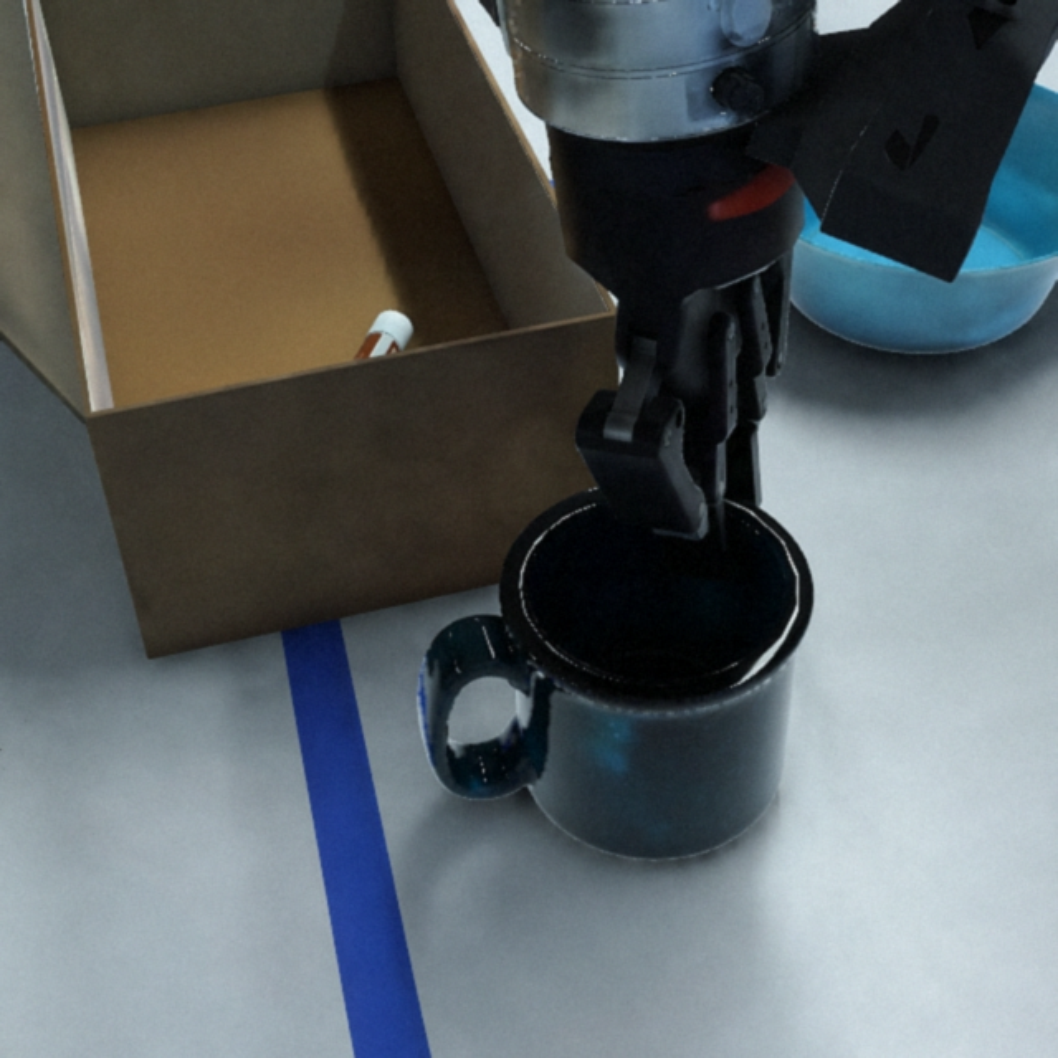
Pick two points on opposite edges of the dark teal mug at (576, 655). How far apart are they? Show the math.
Real size: about 11.7 cm
Edges: (441, 631), (791, 695)
Size in the image = sqrt((791 - 441)^2 + (695 - 631)^2) = 356 px
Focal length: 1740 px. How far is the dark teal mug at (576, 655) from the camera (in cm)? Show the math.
Depth = focal length * real size / size in the image = 1740 * 11.7 / 356 = 57.2 cm
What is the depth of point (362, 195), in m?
0.914
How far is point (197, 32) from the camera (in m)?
0.956
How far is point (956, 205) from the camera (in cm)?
43.1
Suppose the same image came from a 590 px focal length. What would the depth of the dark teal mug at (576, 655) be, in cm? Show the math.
Depth = focal length * real size / size in the image = 590 * 11.7 / 356 = 19.4 cm
